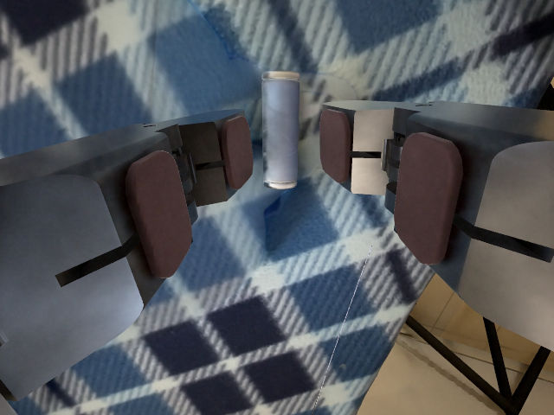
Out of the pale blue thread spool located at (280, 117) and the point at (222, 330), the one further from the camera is the point at (222, 330).
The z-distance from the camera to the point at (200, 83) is 0.16 m.
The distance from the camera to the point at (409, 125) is 0.07 m.
